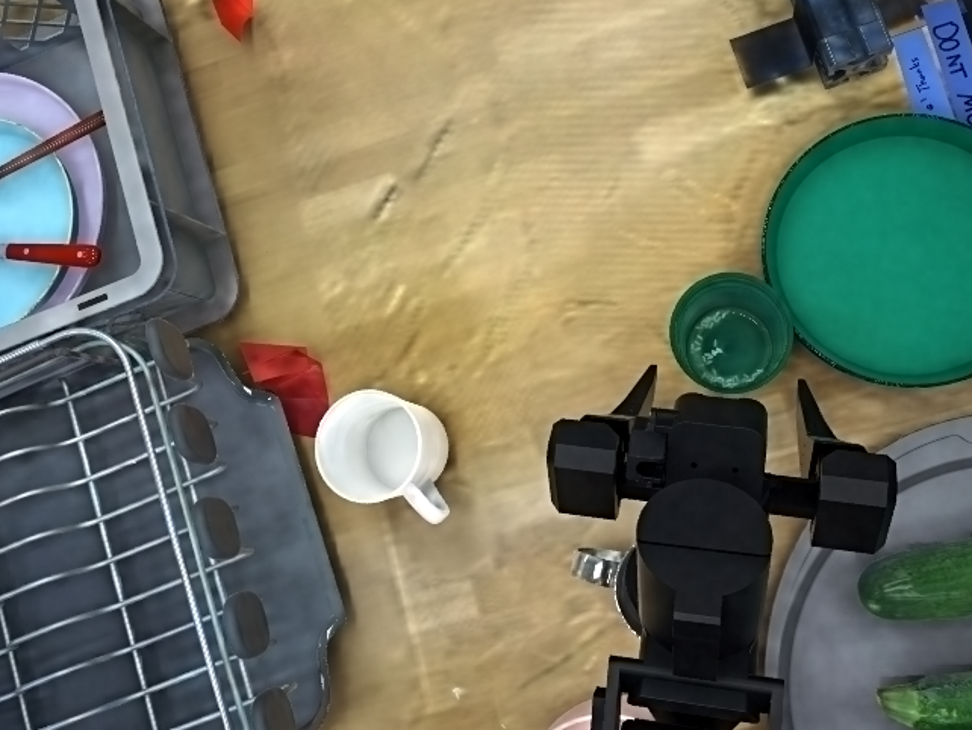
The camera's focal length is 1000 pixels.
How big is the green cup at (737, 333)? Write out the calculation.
Actual span ≈ 7.5 cm
Endpoints: (669, 333), (793, 333)
Span in pixels = 793 - 669 = 124 px
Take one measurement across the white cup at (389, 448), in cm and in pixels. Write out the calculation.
Actual span ≈ 6.7 cm
Endpoints: (374, 502), (403, 400)
Span in pixels = √((403 - 374)² + (502 - 400)²) = 106 px
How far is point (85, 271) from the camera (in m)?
0.772
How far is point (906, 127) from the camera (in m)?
0.680
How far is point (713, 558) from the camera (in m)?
0.414
